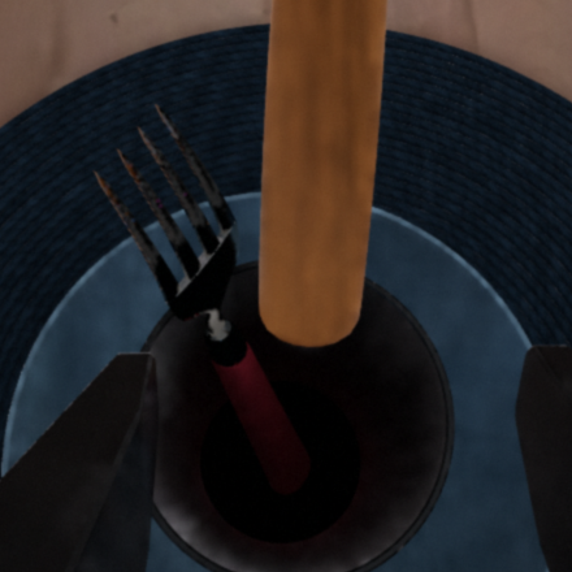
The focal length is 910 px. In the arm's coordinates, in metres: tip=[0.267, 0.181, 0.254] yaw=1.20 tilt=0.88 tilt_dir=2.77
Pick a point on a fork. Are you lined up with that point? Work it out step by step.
Fork: pixel (252, 397)
Going straight down, the gripper lands at: (286, 501)
Offset right in the picture ≈ -0.012 m
Offset up in the picture ≈ 0.024 m
Picture right, in the arm's axes = (cos(yaw), sin(yaw)) = (cos(1.20), sin(1.20)) = (0.362, 0.932)
Picture up, in the arm's axes = (-sin(yaw), cos(yaw)) = (-0.932, 0.362)
Move = offset right × picture right + offset up × picture up = -0.012 × (0.362, 0.932) + 0.024 × (-0.932, 0.362) = (-0.027, -0.002) m
Target = tip + move = (0.267, 0.181) + (-0.027, -0.002) = (0.240, 0.179) m
Distance to move = √((-0.027)² + (-0.002)²) = 0.027 m
Lined up (within 0.02 m)? 0.027 ≥ 0.02, so no
